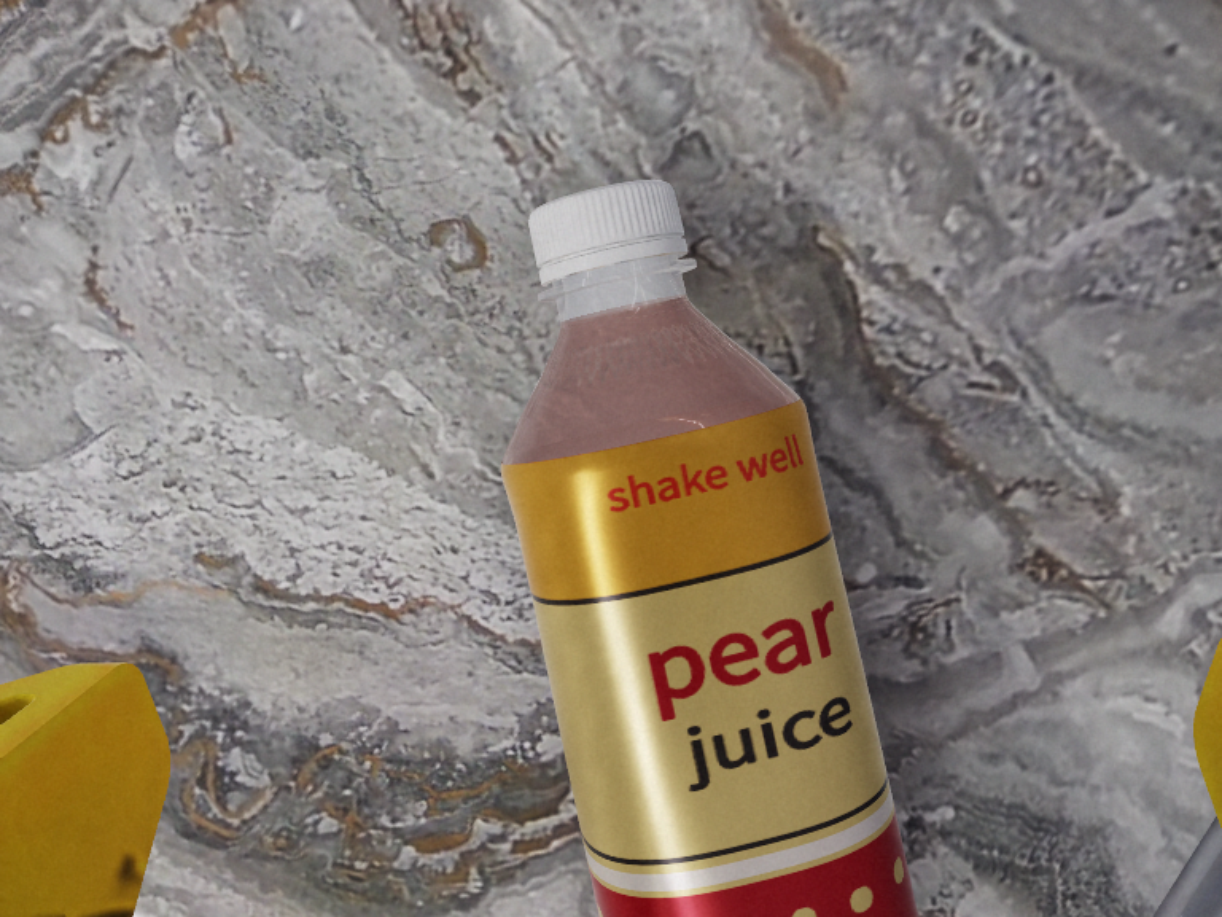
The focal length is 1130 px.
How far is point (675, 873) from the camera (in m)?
0.21
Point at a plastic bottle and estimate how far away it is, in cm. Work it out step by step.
Position in the image: (649, 515)
Edge pixels: (541, 640), (841, 573)
Size in pixels = sqrt((841 - 541)**2 + (640 - 573)**2) = 307 px
True size ~ 5.9 cm
Distance from the camera = focal length * true size / size in pixels = 1130 * 5.9 / 307 = 21.7 cm
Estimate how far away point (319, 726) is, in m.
0.27
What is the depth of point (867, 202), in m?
0.27
